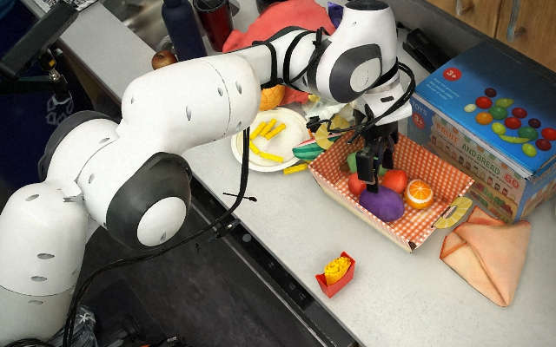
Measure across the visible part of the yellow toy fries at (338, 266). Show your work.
True span ≈ 5.5 cm
Edge pixels: (325, 278), (349, 258)
Apparent span = √((349 - 325)² + (278 - 258)²) = 31 px
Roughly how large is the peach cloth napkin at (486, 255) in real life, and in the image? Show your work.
True span ≈ 14.5 cm
Edge pixels: (444, 242), (522, 266)
Apparent span = √((522 - 444)² + (266 - 242)²) = 82 px
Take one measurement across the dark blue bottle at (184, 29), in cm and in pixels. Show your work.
True span ≈ 7.2 cm
Edge pixels: (168, 35), (197, 25)
Apparent span = √((197 - 168)² + (35 - 25)²) = 31 px
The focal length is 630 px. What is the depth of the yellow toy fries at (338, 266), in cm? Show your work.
Depth = focal length · true span / apparent span = 630 · 5.5 / 31 = 111.8 cm
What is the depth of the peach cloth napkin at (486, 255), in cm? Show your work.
Depth = focal length · true span / apparent span = 630 · 14.5 / 82 = 111.4 cm
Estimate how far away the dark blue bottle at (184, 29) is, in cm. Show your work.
Depth = focal length · true span / apparent span = 630 · 7.2 / 31 = 146.3 cm
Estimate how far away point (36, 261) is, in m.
0.71
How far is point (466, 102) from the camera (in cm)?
115.9
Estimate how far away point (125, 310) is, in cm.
129.9
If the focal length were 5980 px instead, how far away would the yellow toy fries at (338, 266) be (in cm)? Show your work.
Depth = focal length · true span / apparent span = 5980 · 5.5 / 31 = 1061.0 cm
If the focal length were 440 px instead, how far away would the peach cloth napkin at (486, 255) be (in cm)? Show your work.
Depth = focal length · true span / apparent span = 440 · 14.5 / 82 = 77.8 cm
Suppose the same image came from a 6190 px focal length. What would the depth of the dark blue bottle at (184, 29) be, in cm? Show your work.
Depth = focal length · true span / apparent span = 6190 · 7.2 / 31 = 1437.7 cm
